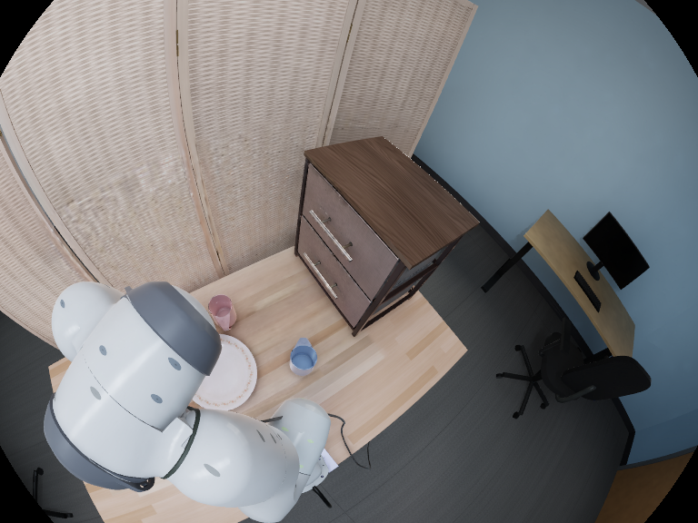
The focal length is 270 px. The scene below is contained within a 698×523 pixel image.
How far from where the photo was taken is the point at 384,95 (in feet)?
2.549

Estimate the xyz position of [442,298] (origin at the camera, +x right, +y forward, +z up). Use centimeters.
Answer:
(74.9, 208.7, -29.6)

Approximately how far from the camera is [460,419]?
154.1 cm

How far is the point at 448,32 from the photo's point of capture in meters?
0.611

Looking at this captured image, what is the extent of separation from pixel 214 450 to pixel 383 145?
2.801 feet

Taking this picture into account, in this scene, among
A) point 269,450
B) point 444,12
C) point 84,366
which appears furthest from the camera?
point 444,12

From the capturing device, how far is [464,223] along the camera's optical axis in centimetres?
67.2

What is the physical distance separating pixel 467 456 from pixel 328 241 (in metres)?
1.728

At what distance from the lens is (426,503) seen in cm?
116.7

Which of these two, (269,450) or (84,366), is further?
(269,450)

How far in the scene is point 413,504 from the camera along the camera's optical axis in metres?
1.158

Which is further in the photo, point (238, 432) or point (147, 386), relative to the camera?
point (238, 432)

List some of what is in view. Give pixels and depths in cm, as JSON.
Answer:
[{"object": "pink cup", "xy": [222, 309], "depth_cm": 86.8}, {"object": "blue cup", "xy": [308, 355], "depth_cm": 84.9}, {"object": "brown drawer cabinet", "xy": [383, 228], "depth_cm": 58.9}]

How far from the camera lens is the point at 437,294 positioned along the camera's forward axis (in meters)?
2.097

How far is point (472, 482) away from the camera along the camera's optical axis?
4.170 ft

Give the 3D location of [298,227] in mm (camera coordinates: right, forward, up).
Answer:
(-175, 928, 118)

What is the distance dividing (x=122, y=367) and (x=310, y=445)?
33.6cm

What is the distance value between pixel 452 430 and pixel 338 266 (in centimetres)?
149.5
